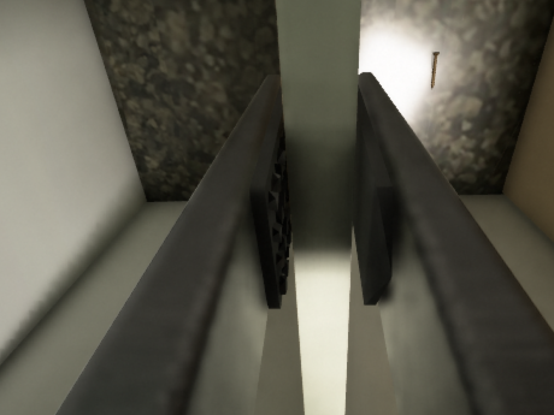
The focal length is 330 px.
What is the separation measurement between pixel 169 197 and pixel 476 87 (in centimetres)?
31.9

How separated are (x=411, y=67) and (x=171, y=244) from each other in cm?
29.6

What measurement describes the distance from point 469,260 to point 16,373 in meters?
0.258

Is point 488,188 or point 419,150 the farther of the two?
point 488,188

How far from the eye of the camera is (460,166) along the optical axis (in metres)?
0.311

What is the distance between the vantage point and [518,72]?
0.857 feet

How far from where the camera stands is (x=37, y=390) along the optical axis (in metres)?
0.197

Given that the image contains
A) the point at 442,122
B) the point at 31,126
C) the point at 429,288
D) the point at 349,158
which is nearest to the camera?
the point at 429,288

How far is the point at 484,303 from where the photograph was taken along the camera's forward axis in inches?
0.97

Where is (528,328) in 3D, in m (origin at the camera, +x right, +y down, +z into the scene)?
(0.018, 0.009, 0.023)

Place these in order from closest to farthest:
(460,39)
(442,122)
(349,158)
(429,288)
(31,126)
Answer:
(429,288), (349,158), (31,126), (460,39), (442,122)

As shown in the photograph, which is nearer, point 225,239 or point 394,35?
point 225,239

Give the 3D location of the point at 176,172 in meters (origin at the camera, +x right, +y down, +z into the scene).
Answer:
(-0.099, -0.037, 0.350)

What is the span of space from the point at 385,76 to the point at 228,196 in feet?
0.926

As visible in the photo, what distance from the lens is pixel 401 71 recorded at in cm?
27.3

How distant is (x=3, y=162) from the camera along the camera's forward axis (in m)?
0.213

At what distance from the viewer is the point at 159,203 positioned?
1.204 feet

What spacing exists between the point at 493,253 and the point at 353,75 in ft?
0.109

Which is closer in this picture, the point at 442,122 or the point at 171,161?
the point at 442,122

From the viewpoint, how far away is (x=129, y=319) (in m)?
0.027

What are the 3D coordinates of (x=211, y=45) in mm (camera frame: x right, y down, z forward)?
(-53, -137, 282)

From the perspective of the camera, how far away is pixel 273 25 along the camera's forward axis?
268 millimetres

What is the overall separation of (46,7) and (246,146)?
0.276 m
